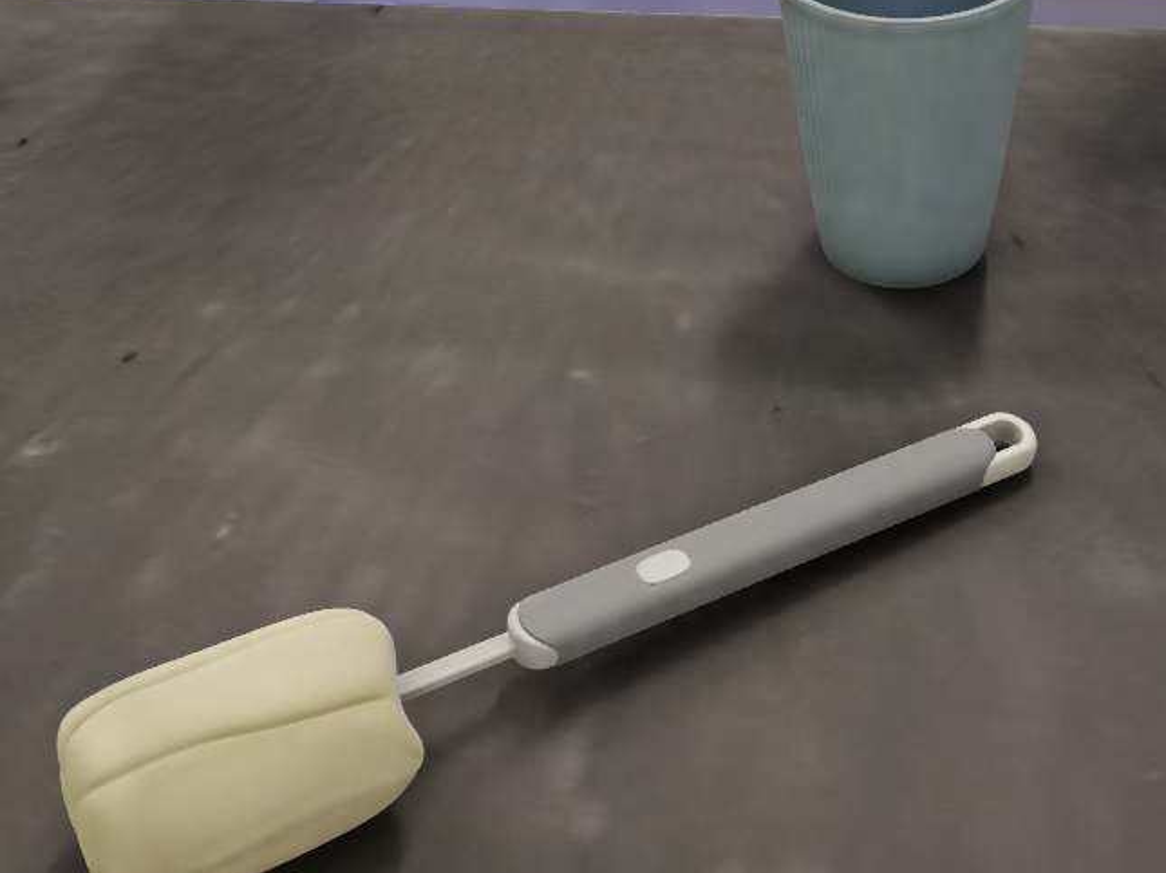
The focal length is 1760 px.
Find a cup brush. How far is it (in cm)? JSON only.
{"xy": [150, 778], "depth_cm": 37.9}
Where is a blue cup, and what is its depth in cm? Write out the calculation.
Pixel: (886, 183)
Edge pixels: (790, 69), (1012, 114)
Size in the image = sqrt((1012 - 790)^2 + (114 - 69)^2) = 227 px
True size: about 7.1 cm
Depth = focal length * true size / size in the image = 1760 * 7.1 / 227 = 55.0 cm
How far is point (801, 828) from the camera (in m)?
0.411
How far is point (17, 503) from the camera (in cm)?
52.1
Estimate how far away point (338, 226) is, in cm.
63.2
